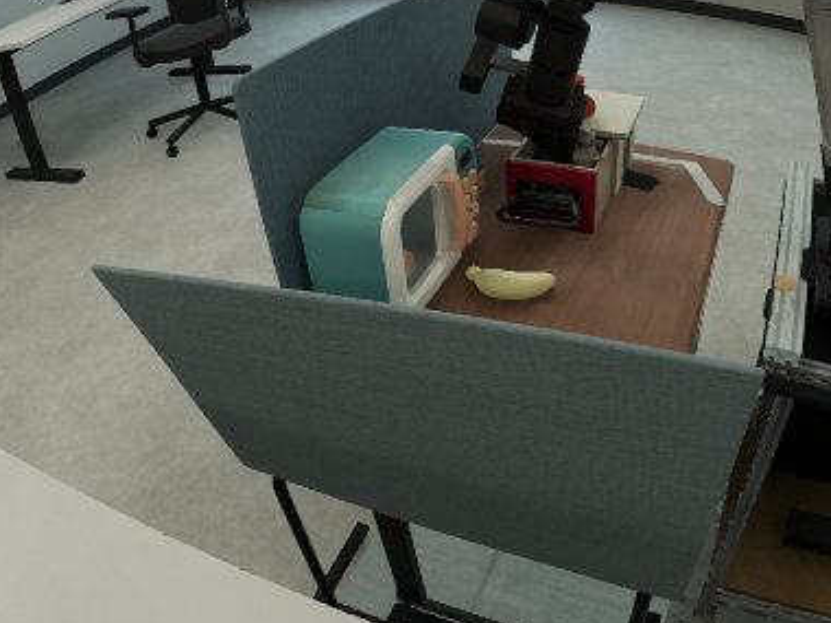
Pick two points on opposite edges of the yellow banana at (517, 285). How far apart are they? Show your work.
True size ≈ 8.0 cm
Edge pixels: (474, 281), (548, 288)
Apparent size = sqrt((548 - 474)^2 + (288 - 281)^2) = 74 px
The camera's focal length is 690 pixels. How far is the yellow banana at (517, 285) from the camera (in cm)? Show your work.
Depth = focal length * true size / apparent size = 690 * 8.0 / 74 = 74.6 cm
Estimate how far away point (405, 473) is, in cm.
74.1
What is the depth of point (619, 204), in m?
0.90
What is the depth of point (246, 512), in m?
1.35
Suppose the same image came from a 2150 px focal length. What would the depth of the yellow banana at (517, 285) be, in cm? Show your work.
Depth = focal length * true size / apparent size = 2150 * 8.0 / 74 = 232.4 cm
